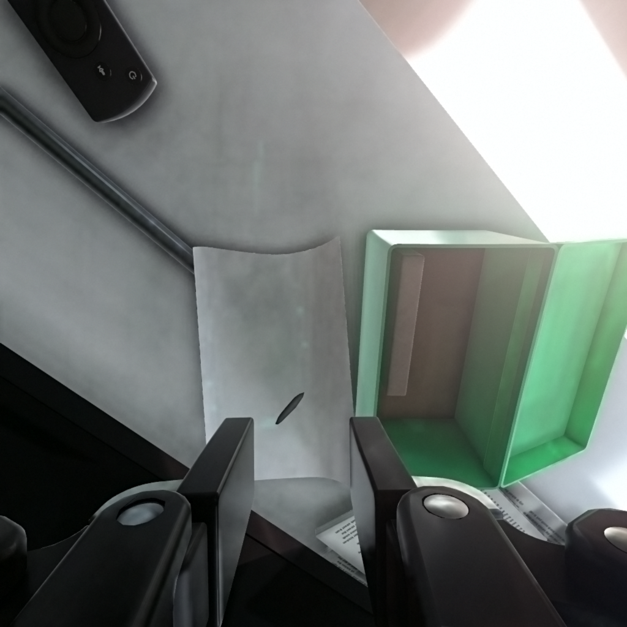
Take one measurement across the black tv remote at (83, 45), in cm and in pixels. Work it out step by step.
True size: about 3.8 cm
Edge pixels: (55, 66), (118, 21)
Size in pixels = sqrt((118 - 55)^2 + (66 - 21)^2) = 77 px
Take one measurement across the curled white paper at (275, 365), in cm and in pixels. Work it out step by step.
True size: about 9.0 cm
Edge pixels: (200, 371), (349, 360)
Size in pixels = sqrt((349 - 200)^2 + (371 - 360)^2) = 149 px
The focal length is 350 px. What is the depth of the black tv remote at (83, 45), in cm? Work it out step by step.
Depth = focal length * true size / size in pixels = 350 * 3.8 / 77 = 17.3 cm
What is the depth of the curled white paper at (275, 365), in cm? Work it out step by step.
Depth = focal length * true size / size in pixels = 350 * 9.0 / 149 = 21.1 cm
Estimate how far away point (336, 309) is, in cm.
20.3
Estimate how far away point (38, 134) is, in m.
0.18
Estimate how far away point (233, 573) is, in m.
0.06
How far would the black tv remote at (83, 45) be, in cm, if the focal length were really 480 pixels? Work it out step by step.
Depth = focal length * true size / size in pixels = 480 * 3.8 / 77 = 23.7 cm
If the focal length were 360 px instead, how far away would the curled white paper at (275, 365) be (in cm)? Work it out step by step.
Depth = focal length * true size / size in pixels = 360 * 9.0 / 149 = 21.7 cm
